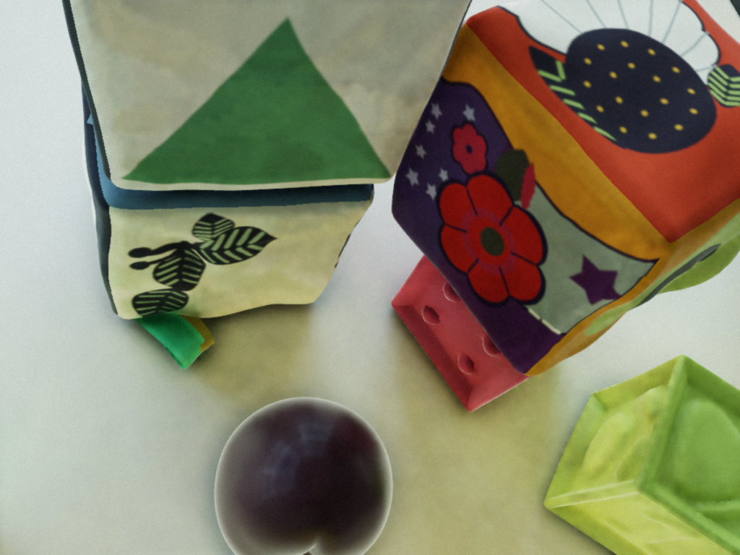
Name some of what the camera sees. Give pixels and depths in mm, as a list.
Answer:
- dark plum [275, 488]: 182 mm

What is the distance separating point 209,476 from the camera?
0.747ft

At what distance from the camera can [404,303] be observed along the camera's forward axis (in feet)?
0.875

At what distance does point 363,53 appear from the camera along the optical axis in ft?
0.449

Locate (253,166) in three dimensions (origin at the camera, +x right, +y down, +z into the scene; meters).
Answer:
(-0.029, -0.027, 0.166)

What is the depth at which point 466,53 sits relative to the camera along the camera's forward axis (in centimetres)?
16.3

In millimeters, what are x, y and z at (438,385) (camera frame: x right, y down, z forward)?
(27, 42, 264)

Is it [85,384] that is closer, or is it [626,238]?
[626,238]

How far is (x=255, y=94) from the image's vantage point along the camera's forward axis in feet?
0.467

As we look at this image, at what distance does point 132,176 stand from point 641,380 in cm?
19.2

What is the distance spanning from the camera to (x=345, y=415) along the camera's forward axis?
203mm

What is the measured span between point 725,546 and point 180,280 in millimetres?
188

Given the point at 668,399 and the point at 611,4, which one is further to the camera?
the point at 668,399

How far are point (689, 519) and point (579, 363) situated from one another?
3.47 inches

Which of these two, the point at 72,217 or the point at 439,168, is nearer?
the point at 439,168

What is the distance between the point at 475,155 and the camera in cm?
17.7

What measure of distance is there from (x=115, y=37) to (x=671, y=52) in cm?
13.0

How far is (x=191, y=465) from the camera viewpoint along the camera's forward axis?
0.747ft
